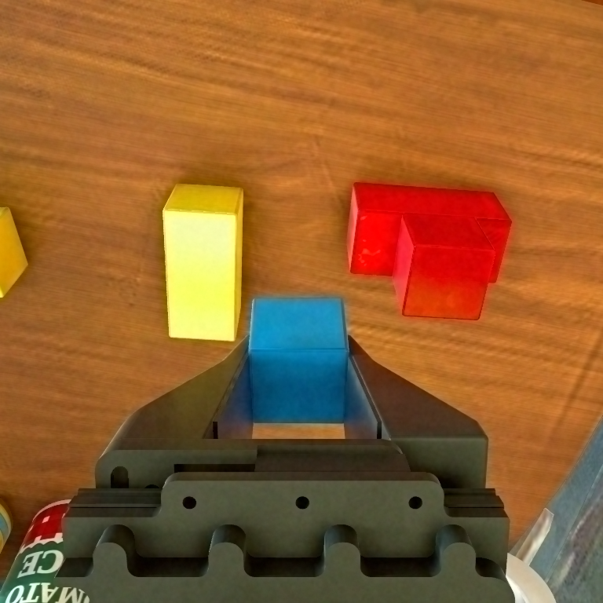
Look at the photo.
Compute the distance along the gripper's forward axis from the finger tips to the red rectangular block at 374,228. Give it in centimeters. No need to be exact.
Approximately 5 cm
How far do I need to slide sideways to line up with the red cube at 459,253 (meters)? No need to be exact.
0.06 m to the right
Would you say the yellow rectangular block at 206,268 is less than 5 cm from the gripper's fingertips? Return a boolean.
False
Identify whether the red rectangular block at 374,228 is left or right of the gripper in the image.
Right
